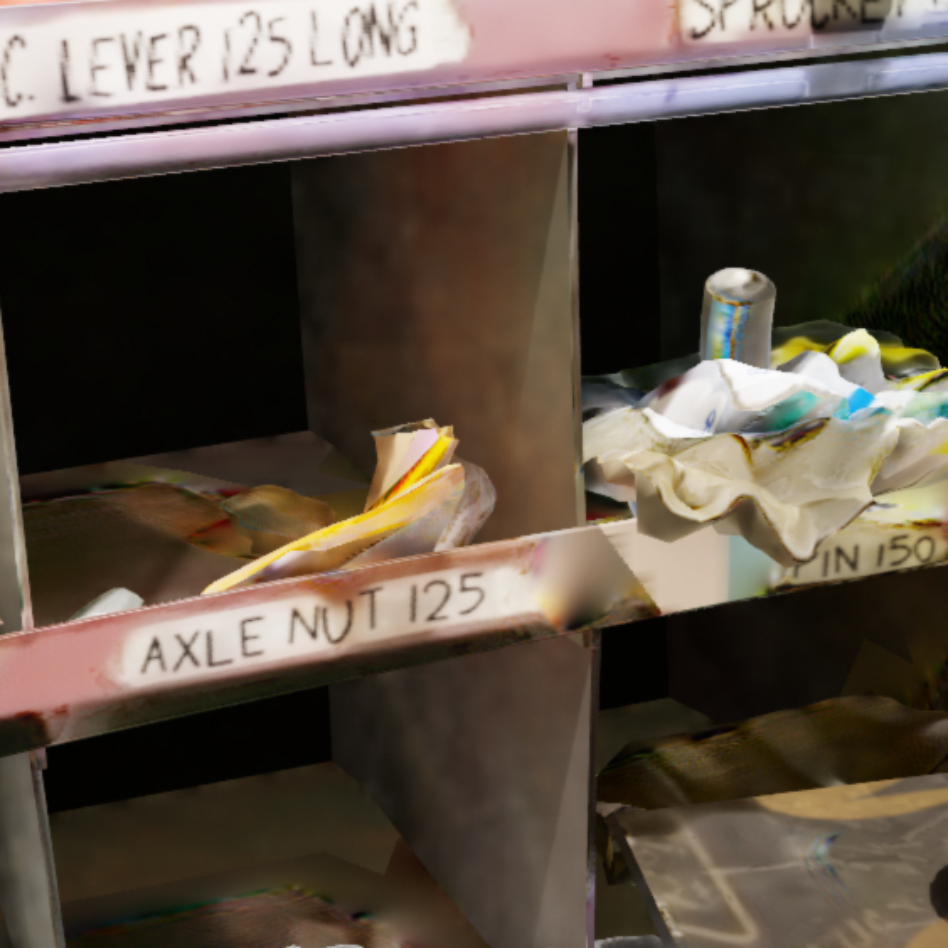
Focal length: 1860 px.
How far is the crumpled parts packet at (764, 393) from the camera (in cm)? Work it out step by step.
True size ~ 9.5 cm
Opposite edges: (631, 407), (857, 384)
Size in the image = sqrt((857 - 631)**2 + (407 - 384)**2) = 227 px
Distance = focal length * true size / size in the image = 1860 * 9.5 / 227 = 77.8 cm
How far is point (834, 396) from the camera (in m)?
0.723
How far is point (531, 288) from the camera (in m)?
0.775
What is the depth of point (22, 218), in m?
1.063
